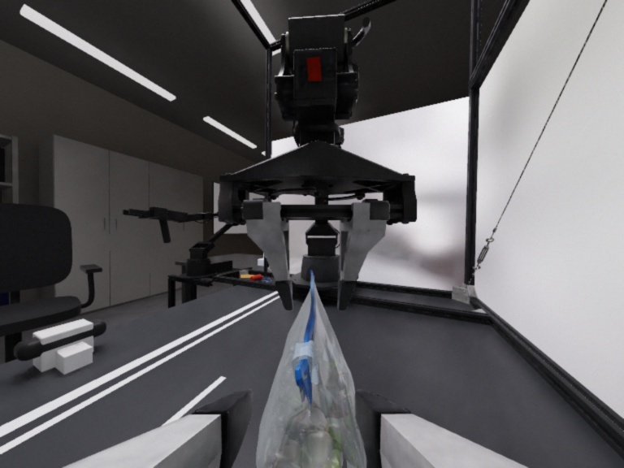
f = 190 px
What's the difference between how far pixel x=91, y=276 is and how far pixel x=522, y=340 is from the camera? 0.993 m.
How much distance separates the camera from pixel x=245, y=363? 0.297 m.
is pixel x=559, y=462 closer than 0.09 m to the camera No.
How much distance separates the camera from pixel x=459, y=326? 0.419 m.
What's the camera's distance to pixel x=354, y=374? 0.276 m.
